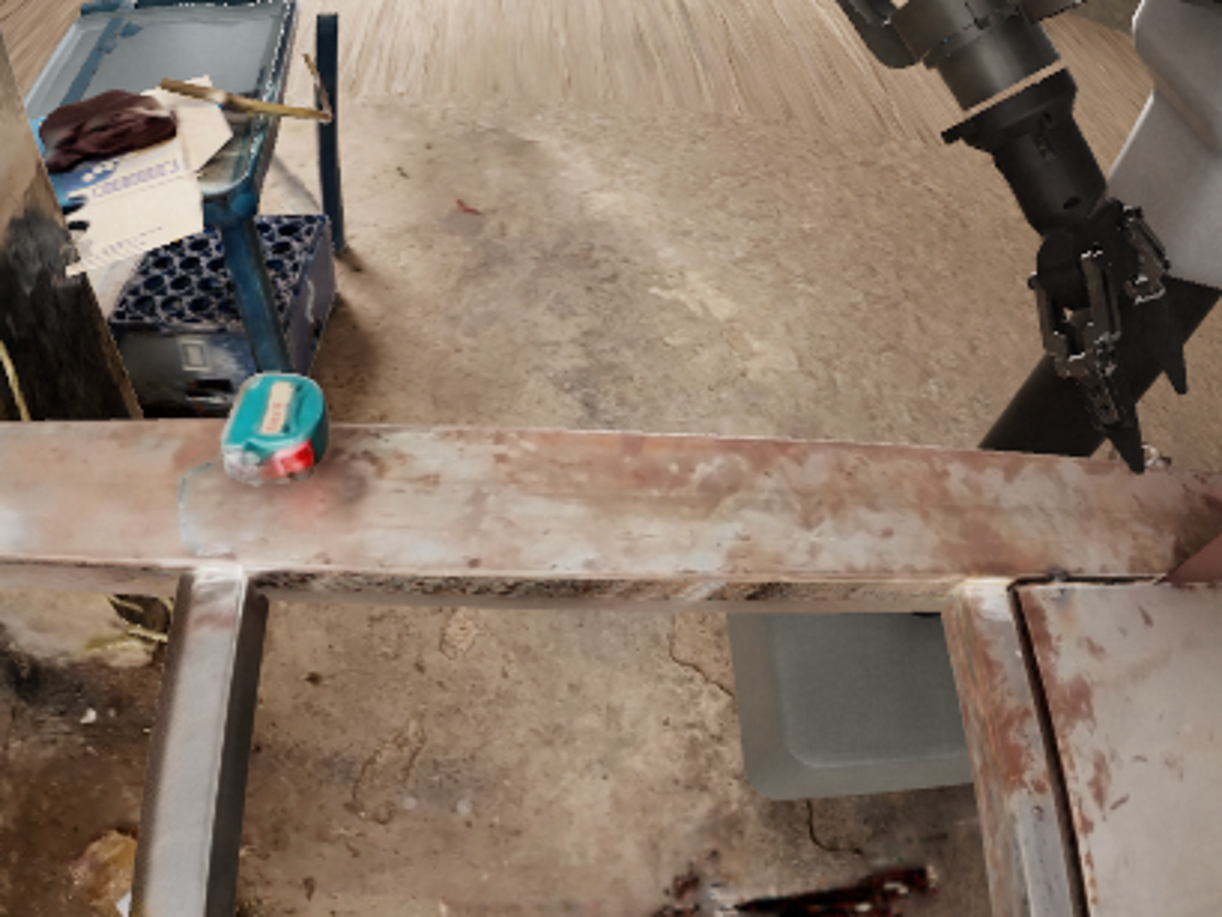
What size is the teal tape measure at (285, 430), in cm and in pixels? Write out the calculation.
Physical size: about 6.1 cm
Opposite edges: (224, 430), (331, 430)
Size in pixels = 331 - 224 = 107 px
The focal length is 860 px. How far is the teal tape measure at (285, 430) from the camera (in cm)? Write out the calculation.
Distance from the camera = focal length * physical size / size in pixels = 860 * 6.1 / 107 = 49.0 cm
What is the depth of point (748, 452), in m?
0.517
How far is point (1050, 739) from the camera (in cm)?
42.5
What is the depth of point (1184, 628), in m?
0.464
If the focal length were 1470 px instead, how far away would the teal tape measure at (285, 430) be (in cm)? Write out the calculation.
Distance from the camera = focal length * physical size / size in pixels = 1470 * 6.1 / 107 = 83.8 cm
